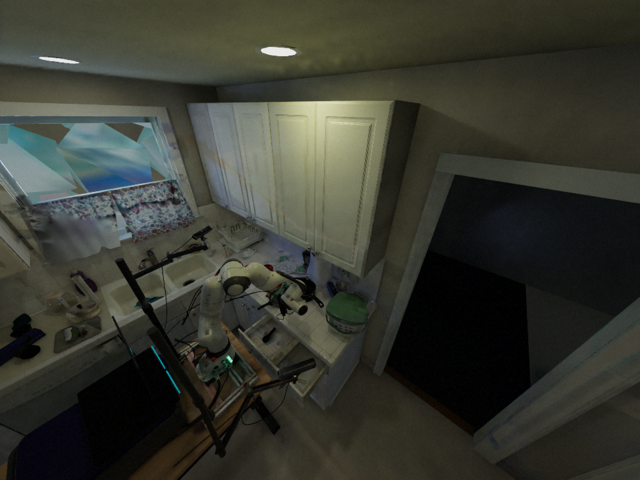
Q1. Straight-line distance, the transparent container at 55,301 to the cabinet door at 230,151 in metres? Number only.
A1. 1.71

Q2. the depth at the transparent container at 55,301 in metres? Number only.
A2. 1.51

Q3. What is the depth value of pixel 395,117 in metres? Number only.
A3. 0.83

